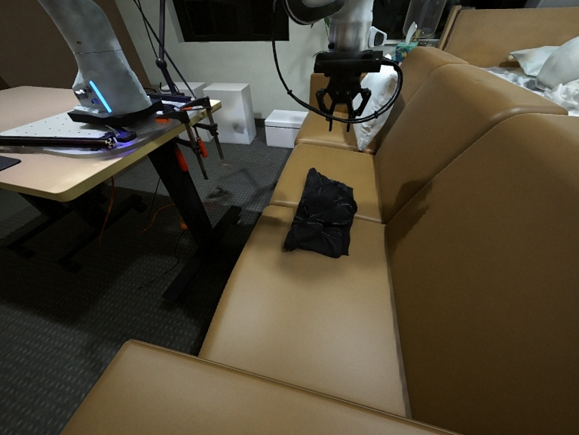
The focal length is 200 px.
the white lidded box at (289,138) distance from viewpoint (centimetres)	208.8
closer: the black garment at (327,206) or the surface at (244,270)	surface at (244,270)
closer to camera (the white box lid at (292,121) vs the surface at (386,329))	surface at (386,329)
how much farther the surface at (250,115) is than the surface at (198,138) (centimetres)	132.4
lens-to-surface at (156,157) distance (centimetres)	70.8
the surface at (165,334)/the surface at (255,383) closer to camera	surface at (255,383)
true distance the white box lid at (292,121) to the white lidded box at (289,138) (centimetres)	16.7
